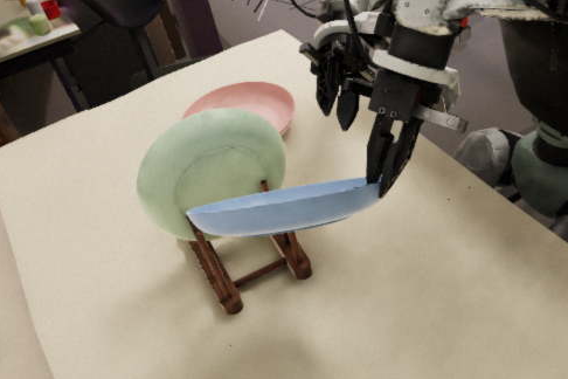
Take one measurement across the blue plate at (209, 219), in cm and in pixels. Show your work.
Real size ≈ 15.8 cm
Opposite edges: (196, 226), (378, 194)
Size in the image = √((378 − 196)² + (226 − 194)²) = 185 px
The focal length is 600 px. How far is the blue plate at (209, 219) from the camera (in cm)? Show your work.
Depth = focal length × real size ÷ size in the image = 600 × 15.8 ÷ 185 = 51.2 cm
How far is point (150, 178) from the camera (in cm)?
67.5
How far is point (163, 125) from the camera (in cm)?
102.6
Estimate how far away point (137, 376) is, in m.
0.680
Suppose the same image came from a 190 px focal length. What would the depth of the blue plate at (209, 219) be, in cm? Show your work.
Depth = focal length × real size ÷ size in the image = 190 × 15.8 ÷ 185 = 16.2 cm
